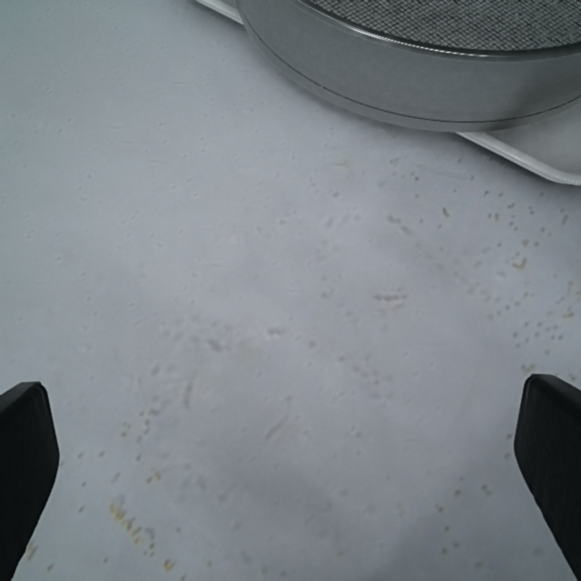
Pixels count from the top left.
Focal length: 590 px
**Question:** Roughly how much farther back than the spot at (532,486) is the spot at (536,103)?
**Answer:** ~0.115 meters

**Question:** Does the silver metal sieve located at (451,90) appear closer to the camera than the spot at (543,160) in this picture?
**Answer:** yes

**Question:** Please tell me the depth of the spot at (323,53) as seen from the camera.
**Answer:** ~0.233 meters

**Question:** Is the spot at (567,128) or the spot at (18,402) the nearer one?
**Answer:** the spot at (18,402)

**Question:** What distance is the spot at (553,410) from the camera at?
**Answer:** ~0.113 meters

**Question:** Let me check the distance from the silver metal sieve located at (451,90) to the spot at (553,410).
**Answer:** ~0.153 meters

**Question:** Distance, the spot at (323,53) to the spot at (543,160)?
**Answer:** ~0.111 meters

